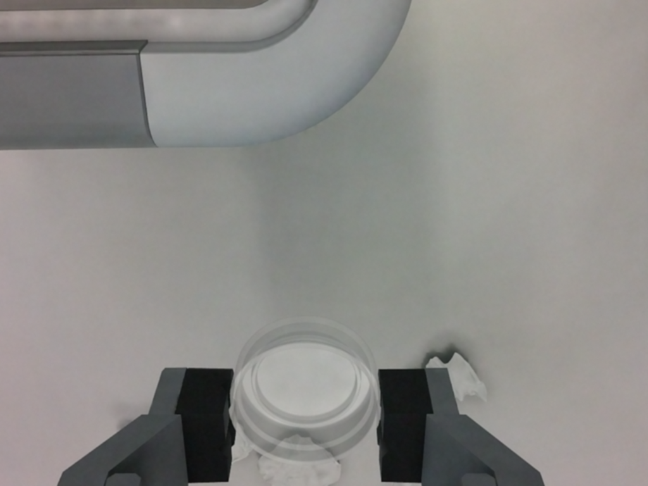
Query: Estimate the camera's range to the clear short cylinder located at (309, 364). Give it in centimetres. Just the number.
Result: 16.5
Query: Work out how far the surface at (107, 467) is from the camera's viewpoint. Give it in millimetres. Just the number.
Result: 130
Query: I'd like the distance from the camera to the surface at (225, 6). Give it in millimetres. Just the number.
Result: 244
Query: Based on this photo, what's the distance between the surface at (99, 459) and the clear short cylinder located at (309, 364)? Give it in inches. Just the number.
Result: 2.0
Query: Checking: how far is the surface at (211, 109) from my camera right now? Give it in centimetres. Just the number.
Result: 15.7
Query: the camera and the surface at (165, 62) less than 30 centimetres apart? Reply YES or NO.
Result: YES
